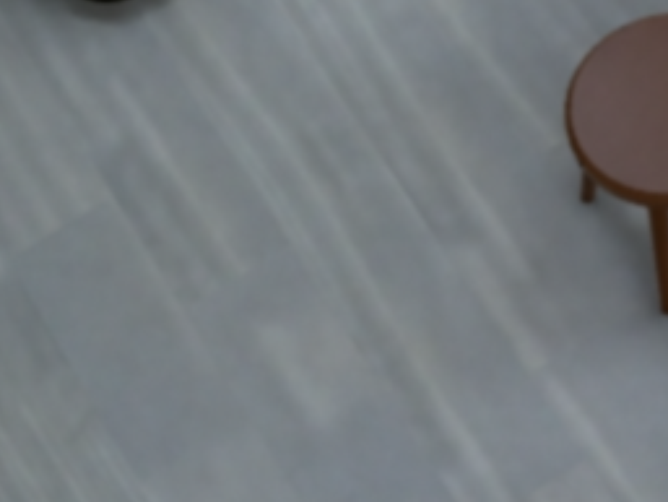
**Give me the range from the camera to the point at (209,310).**
Along the camera's viewing axis, the point at (209,310) is 443 cm out.

**What's the distance between the stool at (643,144) and the point at (305,284)?**
A string stretched from the stool at (643,144) to the point at (305,284) would measure 64 cm.

**How far does the stool at (643,144) lie from the point of view of this shot?**
The stool at (643,144) lies at roughly 403 cm from the camera.

**What distance is the point at (495,433) from the camera at?**
From the lens, the point at (495,433) is about 425 cm away.

**Check whether the distance from the camera to the point at (274,430) is below 200 cm.**
no

**Estimate the real-world distance between the point at (68,412) and the point at (209,310).**
Measured in 3D, the distance from the point at (68,412) to the point at (209,310) is 26 cm.

**In this picture, how far from the camera is the point at (305,284)?**
The camera sees the point at (305,284) at a depth of 442 cm.

**Checking: how far is the point at (107,472) from my camera right now?**
The camera is separated from the point at (107,472) by 434 cm.

